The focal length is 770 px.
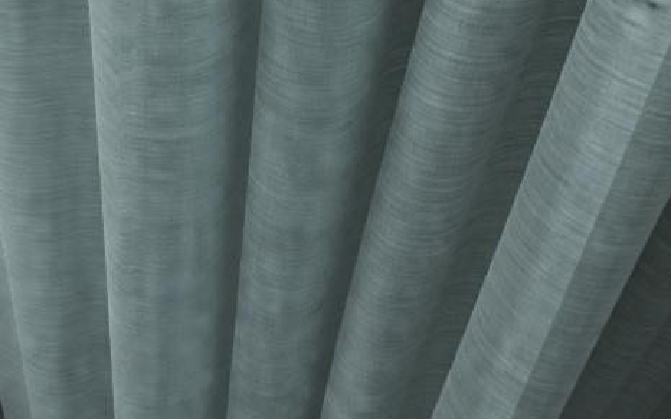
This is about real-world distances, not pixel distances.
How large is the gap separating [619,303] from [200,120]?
0.972 ft

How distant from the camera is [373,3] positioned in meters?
0.305

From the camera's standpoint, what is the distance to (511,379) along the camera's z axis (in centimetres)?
32.0

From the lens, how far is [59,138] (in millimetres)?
500

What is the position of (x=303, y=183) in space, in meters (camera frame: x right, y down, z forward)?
(-0.016, -0.012, 0.354)

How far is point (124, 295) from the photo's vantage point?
1.393 ft

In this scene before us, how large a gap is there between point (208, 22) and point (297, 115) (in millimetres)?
55

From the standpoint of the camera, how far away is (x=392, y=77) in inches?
16.75

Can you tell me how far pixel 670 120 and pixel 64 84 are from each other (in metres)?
0.362

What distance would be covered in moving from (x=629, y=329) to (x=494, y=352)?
221 mm

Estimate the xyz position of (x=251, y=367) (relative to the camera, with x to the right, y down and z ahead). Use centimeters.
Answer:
(-5.0, 9.1, 45.4)

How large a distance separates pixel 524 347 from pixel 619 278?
48 mm

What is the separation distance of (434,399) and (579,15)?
0.285m

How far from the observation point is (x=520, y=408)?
0.326m

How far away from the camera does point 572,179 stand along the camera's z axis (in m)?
0.261

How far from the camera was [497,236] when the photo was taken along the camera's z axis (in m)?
0.443

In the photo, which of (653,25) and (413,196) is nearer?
(653,25)

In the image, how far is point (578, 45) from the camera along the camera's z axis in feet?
0.814

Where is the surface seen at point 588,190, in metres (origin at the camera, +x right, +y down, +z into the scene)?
(0.077, -0.007, 0.258)
